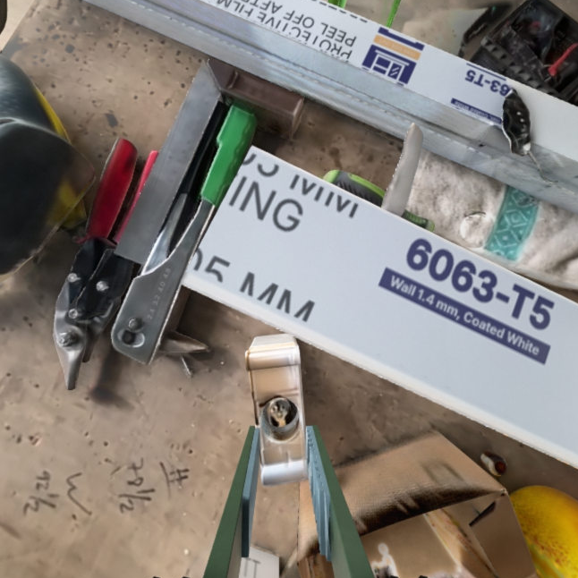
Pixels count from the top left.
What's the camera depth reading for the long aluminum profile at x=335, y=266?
0.068 meters.
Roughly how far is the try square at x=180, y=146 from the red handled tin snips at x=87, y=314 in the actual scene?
0.174 meters.
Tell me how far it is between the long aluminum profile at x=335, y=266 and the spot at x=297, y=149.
0.200 meters.
